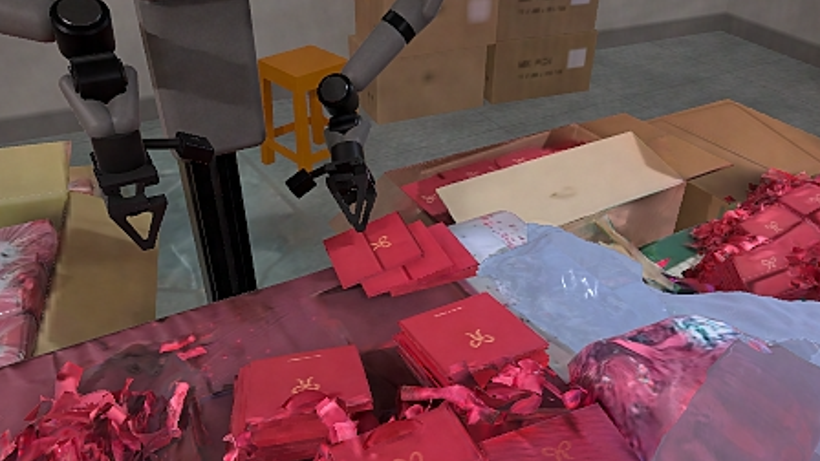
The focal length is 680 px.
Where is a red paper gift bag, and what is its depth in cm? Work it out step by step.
Location: (381, 242)
Opposite edges: (333, 264), (411, 233)
Size in pixels = √((411 − 333)² + (264 − 233)²) = 84 px
Real size ≈ 13.8 cm
Distance = focal length × real size ÷ size in pixels = 680 × 13.8 ÷ 84 = 111.7 cm
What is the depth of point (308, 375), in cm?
83.7
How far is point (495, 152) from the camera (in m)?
1.716
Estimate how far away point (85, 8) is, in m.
0.773
